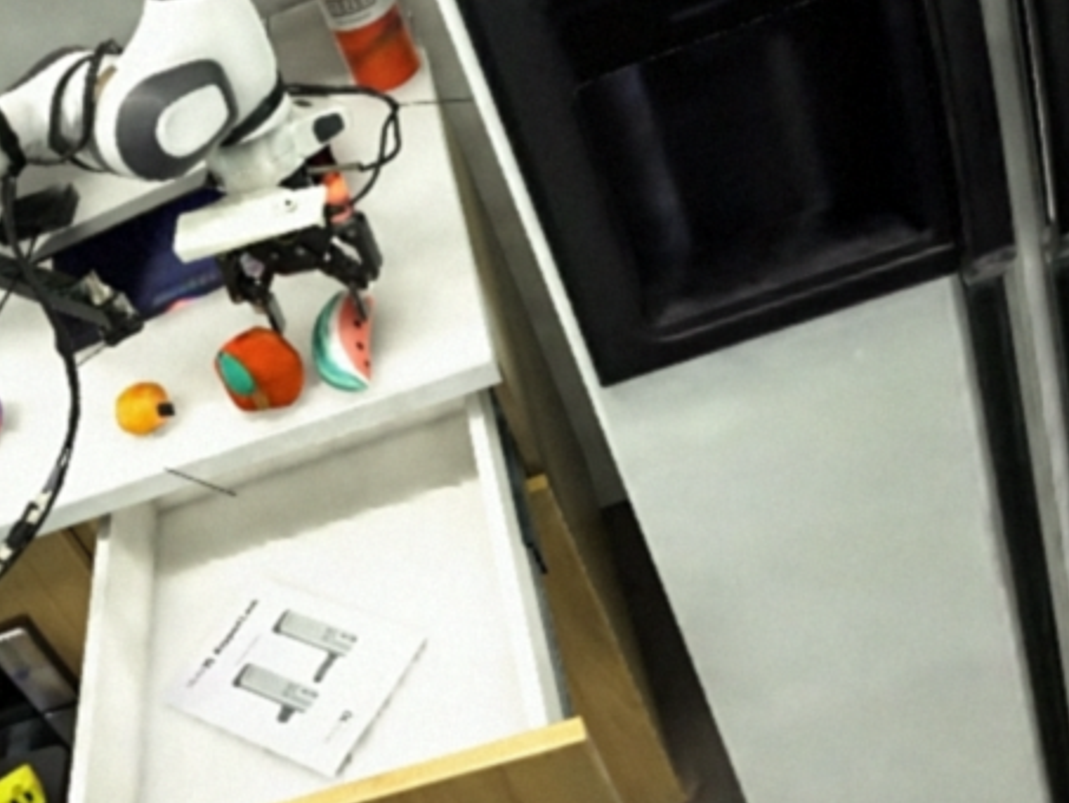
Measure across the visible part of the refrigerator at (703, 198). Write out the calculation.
Actual size: about 31.1 cm
Edge pixels: (538, 262), (994, 87)
Size in pixels = sqrt((994 - 538)^2 + (262 - 87)^2) = 488 px
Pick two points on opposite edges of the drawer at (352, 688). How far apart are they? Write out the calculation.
Actual size: about 41.3 cm
Edge pixels: (71, 782), (552, 623)
Size in pixels = sqrt((552 - 71)^2 + (782 - 623)^2) = 507 px
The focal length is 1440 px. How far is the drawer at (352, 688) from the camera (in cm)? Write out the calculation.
Depth = focal length * actual size / size in pixels = 1440 * 41.3 / 507 = 117.3 cm
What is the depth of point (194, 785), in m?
1.246
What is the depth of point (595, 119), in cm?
101.7
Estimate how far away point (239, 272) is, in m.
1.326
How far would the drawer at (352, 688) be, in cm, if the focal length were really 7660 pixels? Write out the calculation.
Depth = focal length * actual size / size in pixels = 7660 * 41.3 / 507 = 624.0 cm
